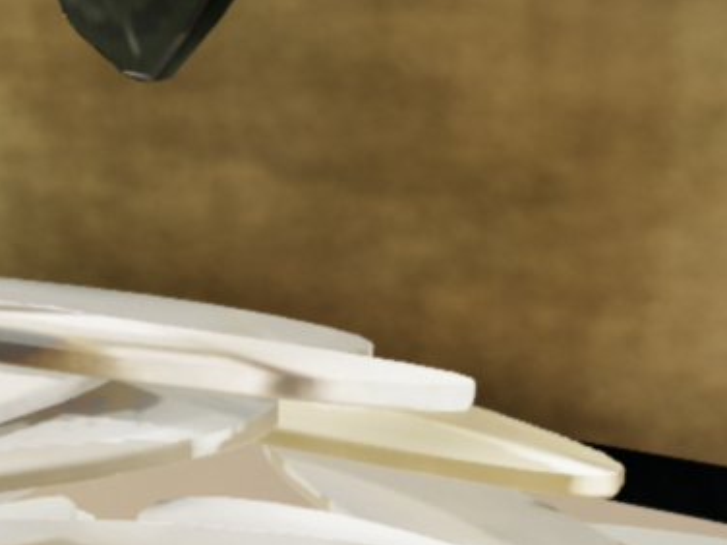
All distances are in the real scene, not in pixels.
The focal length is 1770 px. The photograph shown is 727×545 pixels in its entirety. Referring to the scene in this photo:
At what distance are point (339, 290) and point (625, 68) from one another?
52 mm

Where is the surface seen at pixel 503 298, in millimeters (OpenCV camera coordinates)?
(18, 3, 232)

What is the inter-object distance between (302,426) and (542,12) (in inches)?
2.25

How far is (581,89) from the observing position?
0.706ft

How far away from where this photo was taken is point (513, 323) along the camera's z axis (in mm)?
233

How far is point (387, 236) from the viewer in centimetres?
23.3

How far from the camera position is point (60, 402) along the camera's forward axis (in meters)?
0.202

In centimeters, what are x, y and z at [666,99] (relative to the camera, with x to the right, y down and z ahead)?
(3.6, -2.1, 21.2)

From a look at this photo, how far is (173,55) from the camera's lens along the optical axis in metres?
0.153

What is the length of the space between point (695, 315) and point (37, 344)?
0.082 metres

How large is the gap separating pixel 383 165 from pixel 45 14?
0.048 metres

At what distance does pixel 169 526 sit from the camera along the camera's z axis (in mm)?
177

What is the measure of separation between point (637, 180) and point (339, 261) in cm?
4.3

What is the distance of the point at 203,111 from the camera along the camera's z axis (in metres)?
0.233

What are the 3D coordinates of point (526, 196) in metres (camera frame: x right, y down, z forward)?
(0.021, -0.010, 0.224)

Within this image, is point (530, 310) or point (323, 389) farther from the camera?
point (530, 310)

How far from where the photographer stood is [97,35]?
0.154m

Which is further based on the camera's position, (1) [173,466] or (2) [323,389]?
(1) [173,466]

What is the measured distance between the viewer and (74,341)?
0.201 m

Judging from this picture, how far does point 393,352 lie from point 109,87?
52 millimetres
